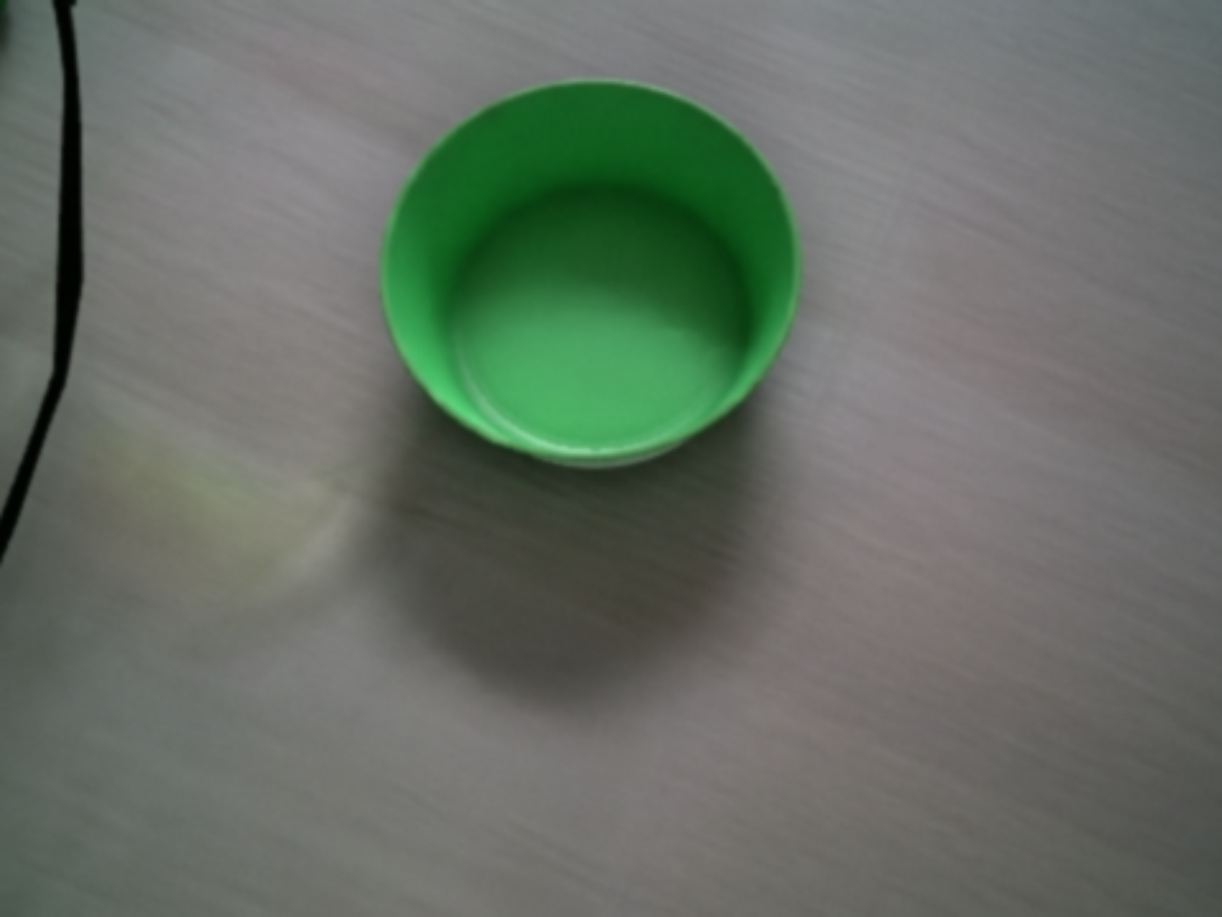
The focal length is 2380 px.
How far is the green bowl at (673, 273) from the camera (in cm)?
66.1
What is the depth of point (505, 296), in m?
0.68
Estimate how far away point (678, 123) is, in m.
0.67
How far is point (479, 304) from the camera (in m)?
0.68
